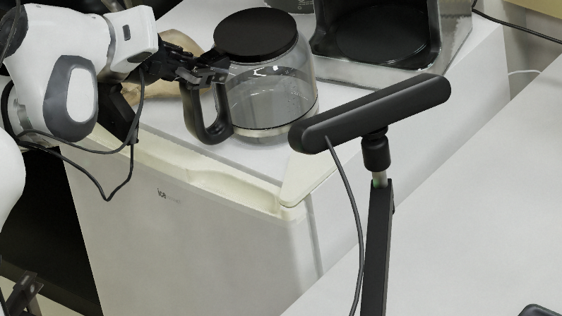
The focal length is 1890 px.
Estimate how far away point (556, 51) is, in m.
3.080
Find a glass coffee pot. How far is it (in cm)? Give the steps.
Pixel: (278, 63)
Endpoints: (236, 12), (257, 148)
Size in the image = sqrt((257 - 236)^2 + (148 - 12)^2) = 138 px
True size: about 19.5 cm
Depth = focal length * true size / size in the image = 1890 * 19.5 / 138 = 267.1 cm
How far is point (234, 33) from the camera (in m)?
2.641
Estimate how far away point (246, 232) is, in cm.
267.6
